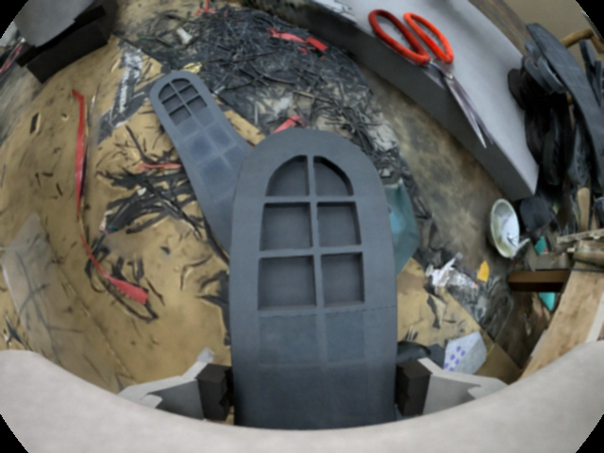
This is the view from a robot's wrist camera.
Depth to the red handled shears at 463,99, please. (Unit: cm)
22.7
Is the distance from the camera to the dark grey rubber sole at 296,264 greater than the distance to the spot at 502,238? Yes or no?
No
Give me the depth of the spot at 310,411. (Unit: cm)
7.5
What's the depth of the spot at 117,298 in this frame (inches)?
7.3
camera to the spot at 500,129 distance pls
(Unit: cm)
25.4
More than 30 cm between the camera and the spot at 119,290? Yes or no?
No
